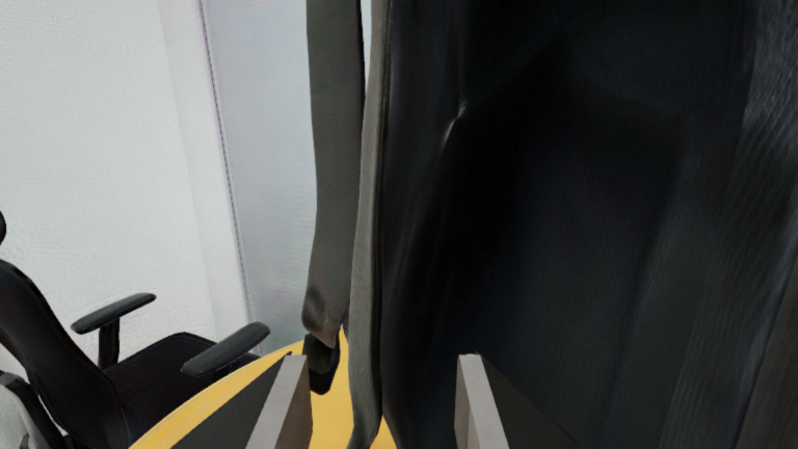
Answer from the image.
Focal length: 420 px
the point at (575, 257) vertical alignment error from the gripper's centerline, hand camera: 25 millimeters up
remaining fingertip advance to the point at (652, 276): 15 millimeters
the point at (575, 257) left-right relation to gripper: right
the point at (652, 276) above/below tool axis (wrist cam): 30 millimeters up
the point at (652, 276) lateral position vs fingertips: 83 millimeters right
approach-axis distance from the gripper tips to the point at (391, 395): 131 millimeters
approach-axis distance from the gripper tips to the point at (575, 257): 44 millimeters
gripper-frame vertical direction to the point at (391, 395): down
